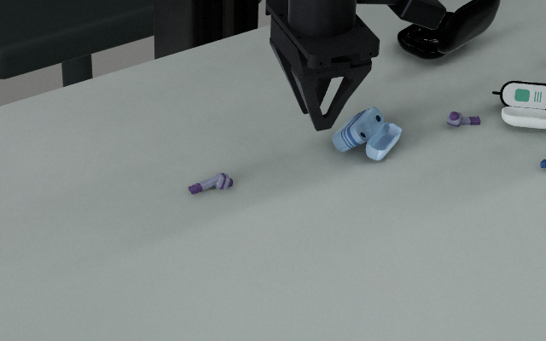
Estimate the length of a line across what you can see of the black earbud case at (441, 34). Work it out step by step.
True size ≈ 10.3 cm
Edge pixels: (403, 50), (496, 13)
Apparent size = √((496 − 403)² + (50 − 13)²) = 100 px
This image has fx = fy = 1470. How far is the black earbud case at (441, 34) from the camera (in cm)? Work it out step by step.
Distance = focal length × true size ÷ apparent size = 1470 × 10.3 ÷ 100 = 151.4 cm
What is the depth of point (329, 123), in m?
1.287
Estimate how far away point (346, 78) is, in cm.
126.3
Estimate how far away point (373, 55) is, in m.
1.221
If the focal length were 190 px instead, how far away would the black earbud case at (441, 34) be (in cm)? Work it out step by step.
Distance = focal length × true size ÷ apparent size = 190 × 10.3 ÷ 100 = 19.6 cm
